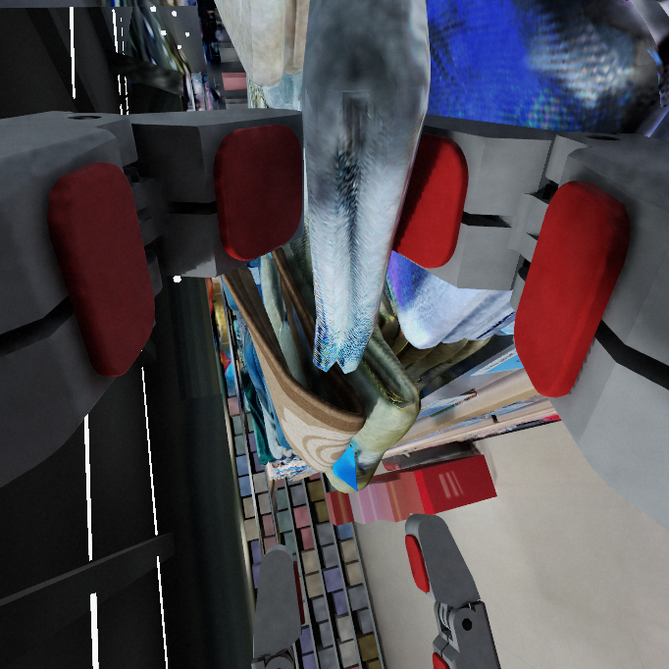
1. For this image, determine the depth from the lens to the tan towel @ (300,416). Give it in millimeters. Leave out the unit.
252
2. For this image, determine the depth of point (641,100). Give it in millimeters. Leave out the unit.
86
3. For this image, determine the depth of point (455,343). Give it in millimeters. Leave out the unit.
258
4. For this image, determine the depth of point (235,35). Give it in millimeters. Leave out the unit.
265
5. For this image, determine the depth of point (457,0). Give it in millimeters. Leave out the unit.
131
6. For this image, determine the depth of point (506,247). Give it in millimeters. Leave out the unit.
98
